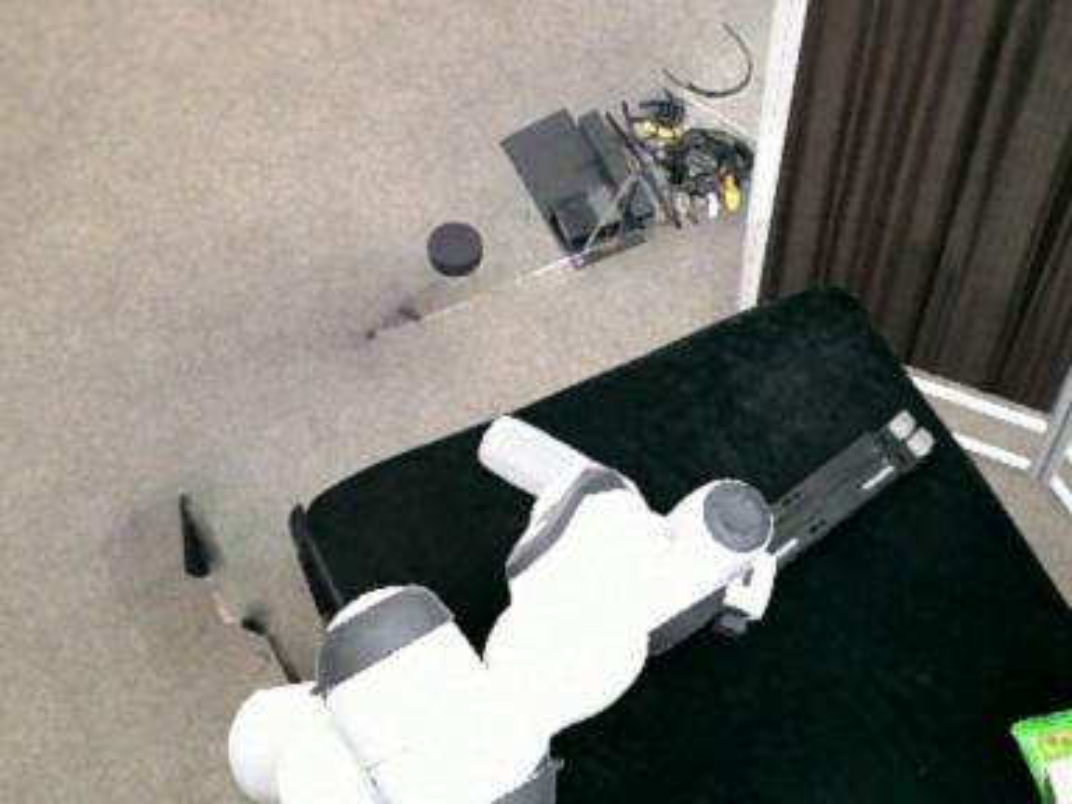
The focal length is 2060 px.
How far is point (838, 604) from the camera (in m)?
2.287
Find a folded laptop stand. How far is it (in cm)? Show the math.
Position in the image: (822, 512)
Edge pixels: (823, 466), (856, 510)
Size in the image = sqrt((856 - 823)**2 + (510 - 466)**2) = 55 px
True size ~ 6.5 cm
Depth = focal length * true size / size in the image = 2060 * 6.5 / 55 = 243.5 cm
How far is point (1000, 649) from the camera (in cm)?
227.3
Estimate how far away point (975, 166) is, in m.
2.637
